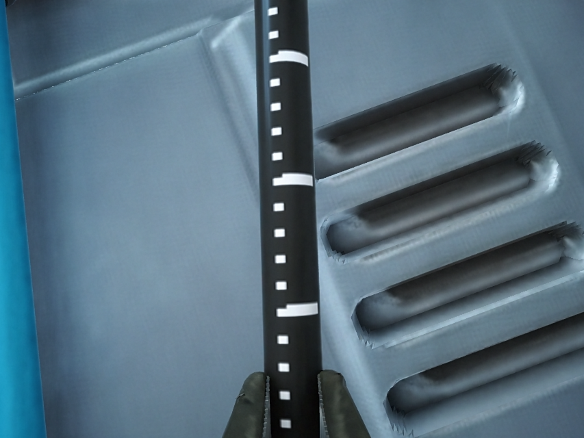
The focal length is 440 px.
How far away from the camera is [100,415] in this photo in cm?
18.6

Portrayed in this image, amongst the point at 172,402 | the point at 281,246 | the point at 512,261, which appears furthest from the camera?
the point at 512,261

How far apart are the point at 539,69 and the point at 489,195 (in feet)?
0.196

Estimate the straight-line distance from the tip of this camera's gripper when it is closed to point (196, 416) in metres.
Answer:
0.107

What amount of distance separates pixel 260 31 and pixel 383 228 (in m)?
0.128

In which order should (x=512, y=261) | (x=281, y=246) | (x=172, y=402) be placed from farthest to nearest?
(x=512, y=261) → (x=172, y=402) → (x=281, y=246)

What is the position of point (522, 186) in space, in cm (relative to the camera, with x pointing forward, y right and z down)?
(21.2, 11.0, -1.6)

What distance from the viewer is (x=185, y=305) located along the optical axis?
191 mm

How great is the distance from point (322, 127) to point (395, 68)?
0.043m

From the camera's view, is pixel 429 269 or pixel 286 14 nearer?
pixel 286 14

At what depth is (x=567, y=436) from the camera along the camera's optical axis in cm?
18.3

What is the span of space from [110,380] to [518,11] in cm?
24.6

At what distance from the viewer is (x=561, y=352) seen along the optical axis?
0.204 metres

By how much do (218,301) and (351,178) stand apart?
0.262ft

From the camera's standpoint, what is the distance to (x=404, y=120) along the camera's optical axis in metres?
0.215

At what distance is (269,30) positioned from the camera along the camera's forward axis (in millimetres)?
100

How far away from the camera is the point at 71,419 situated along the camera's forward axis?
18.6 centimetres

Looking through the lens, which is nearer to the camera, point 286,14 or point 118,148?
point 286,14

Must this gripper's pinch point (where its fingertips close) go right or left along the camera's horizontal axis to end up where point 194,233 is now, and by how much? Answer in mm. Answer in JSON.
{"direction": "left", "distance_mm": 44}

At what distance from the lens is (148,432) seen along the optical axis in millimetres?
186

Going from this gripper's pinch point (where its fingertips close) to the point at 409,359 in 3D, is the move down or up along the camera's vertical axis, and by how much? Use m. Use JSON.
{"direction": "down", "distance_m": 0.021}

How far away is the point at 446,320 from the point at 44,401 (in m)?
0.176

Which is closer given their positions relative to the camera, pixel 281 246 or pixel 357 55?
pixel 281 246

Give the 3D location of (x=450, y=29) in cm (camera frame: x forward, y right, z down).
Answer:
(20.2, 7.2, -8.6)

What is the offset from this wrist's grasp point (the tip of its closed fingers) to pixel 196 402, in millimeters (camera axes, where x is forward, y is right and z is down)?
(88, -41, 40)

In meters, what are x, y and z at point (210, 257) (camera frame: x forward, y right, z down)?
(0.194, -0.036, 0.017)

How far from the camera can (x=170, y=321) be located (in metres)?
0.191
